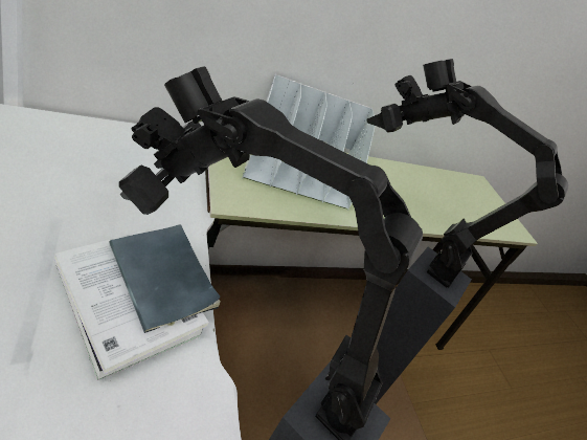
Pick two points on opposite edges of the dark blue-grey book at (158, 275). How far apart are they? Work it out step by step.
Real size ≈ 14.7 cm
Edges: (126, 288), (198, 260)
Apparent size = √((198 - 126)² + (288 - 260)²) = 77 px
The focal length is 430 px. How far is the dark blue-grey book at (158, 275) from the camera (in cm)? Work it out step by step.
Distance = focal length × real size / apparent size = 430 × 14.7 / 77 = 82.1 cm
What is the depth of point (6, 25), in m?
1.07
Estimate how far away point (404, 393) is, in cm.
170.6
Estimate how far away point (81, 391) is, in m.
0.69
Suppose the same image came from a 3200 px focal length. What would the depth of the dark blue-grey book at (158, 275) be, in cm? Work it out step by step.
Distance = focal length × real size / apparent size = 3200 × 14.7 / 77 = 610.9 cm
